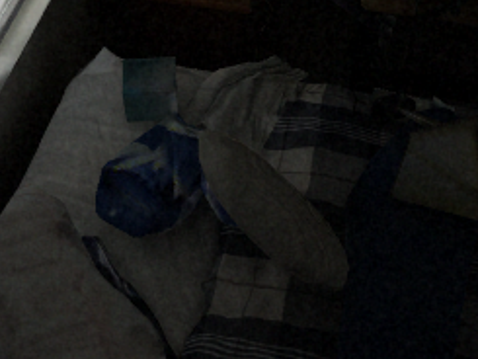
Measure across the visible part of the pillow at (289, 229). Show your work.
Physical size ≈ 40.2 cm
Endpoints: (199, 139), (344, 284)
Apparent size = √((344 − 199)² + (284 − 139)²) = 205 px
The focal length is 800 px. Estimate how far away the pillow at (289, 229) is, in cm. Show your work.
Depth = focal length × physical size / apparent size = 800 × 40.2 / 205 = 156.9 cm
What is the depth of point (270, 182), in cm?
152.2
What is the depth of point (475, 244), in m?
1.770
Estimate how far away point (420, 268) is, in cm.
164.6
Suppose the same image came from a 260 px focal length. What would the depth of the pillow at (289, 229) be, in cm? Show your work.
Depth = focal length × physical size / apparent size = 260 × 40.2 / 205 = 51.0 cm
